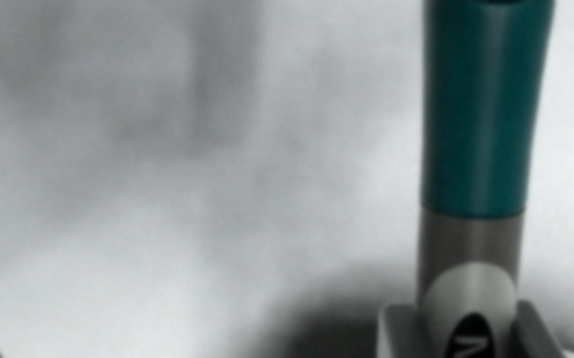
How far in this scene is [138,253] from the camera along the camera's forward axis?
303mm

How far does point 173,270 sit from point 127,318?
22mm

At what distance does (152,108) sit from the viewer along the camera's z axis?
0.940ft

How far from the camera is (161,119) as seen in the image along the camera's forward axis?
28.8 cm

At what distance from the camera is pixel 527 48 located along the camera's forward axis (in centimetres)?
14.1

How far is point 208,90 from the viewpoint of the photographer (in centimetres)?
28.5

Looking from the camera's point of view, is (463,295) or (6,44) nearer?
(463,295)

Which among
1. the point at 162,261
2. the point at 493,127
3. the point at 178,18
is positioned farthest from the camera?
the point at 162,261

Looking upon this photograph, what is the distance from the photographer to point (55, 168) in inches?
11.51

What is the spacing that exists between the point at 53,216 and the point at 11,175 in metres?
0.017

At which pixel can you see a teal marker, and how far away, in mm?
(509,39), 140 mm

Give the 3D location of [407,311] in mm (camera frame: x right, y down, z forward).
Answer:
(19, 21, 163)

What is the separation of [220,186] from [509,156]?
0.158 metres

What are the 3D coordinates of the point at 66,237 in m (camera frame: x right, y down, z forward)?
(-0.065, 0.017, 0.301)

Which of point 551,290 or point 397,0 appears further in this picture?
point 551,290

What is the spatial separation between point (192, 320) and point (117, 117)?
0.223ft

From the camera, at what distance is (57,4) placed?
275mm

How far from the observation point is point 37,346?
31.4cm
